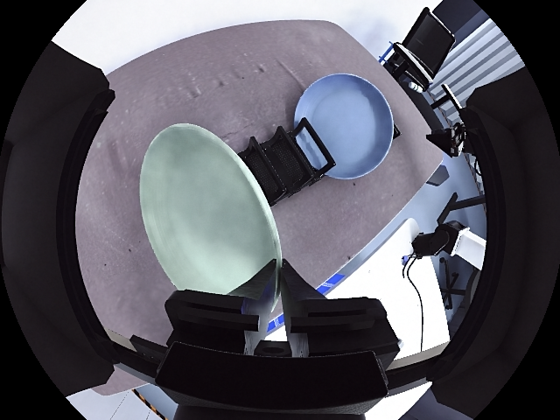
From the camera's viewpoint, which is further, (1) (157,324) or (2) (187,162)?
(1) (157,324)

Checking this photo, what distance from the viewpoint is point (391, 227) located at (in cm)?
134.3

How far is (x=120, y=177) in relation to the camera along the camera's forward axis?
30.0 cm

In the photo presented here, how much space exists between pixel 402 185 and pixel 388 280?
0.254 meters

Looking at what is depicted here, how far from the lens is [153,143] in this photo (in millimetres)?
153

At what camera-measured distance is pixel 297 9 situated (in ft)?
1.587

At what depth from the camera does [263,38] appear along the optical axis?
45.1 centimetres

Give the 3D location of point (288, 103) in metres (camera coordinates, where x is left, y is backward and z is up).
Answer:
(-0.020, -0.415, 0.250)

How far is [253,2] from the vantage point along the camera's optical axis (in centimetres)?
38.9

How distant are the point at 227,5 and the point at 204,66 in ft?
0.920

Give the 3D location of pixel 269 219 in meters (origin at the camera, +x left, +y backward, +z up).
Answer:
(0.006, -0.109, -0.005)

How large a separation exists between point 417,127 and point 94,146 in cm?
96.2

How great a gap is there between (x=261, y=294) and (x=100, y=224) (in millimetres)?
399

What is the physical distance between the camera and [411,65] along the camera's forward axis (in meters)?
0.541

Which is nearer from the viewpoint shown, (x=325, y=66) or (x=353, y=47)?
(x=325, y=66)

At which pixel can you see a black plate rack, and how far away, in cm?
(283,166), 35.9 cm

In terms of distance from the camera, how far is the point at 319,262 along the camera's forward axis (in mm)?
366
